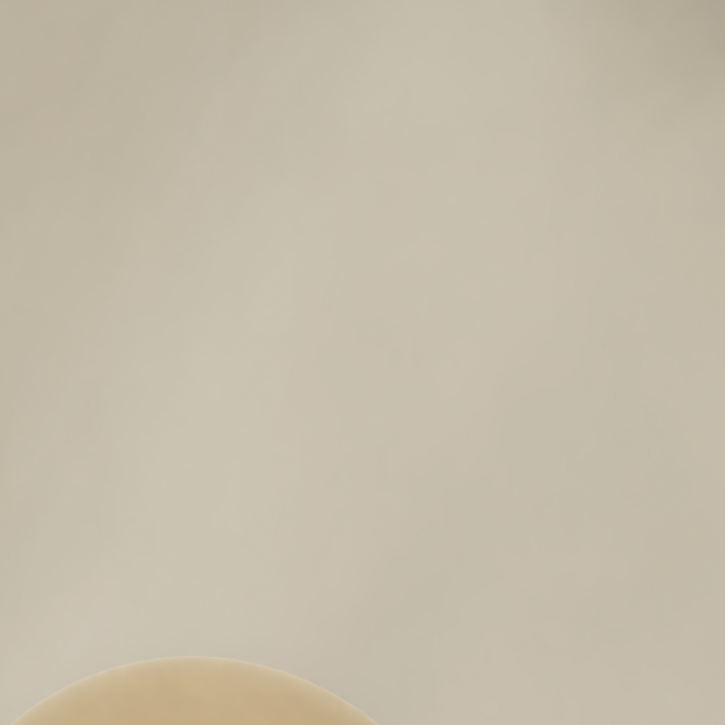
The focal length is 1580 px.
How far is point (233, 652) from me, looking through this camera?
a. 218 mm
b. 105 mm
a. 218 mm
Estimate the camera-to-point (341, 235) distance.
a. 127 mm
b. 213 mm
b. 213 mm
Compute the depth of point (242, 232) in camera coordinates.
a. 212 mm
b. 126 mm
a. 212 mm
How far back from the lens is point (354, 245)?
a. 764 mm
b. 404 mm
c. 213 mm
c. 213 mm
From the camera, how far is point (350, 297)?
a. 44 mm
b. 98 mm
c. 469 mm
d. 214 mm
d. 214 mm
